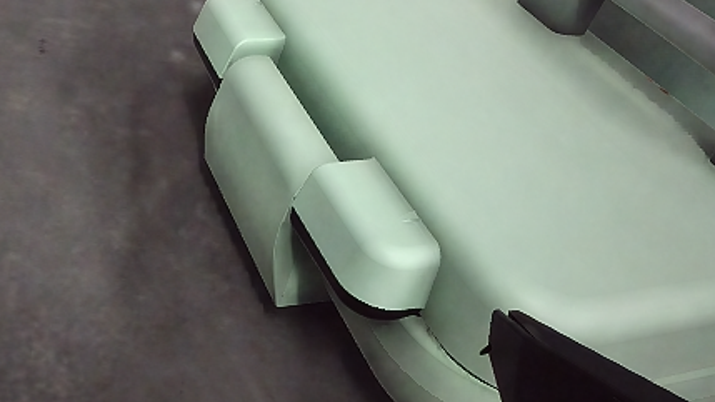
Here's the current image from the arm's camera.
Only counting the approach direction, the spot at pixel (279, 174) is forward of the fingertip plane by 0.148 m.
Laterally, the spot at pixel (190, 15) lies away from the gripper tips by 0.006 m left.
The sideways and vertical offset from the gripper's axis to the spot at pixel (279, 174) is 0.026 m right and 0.024 m down.
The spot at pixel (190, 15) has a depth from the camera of 0.492 m.
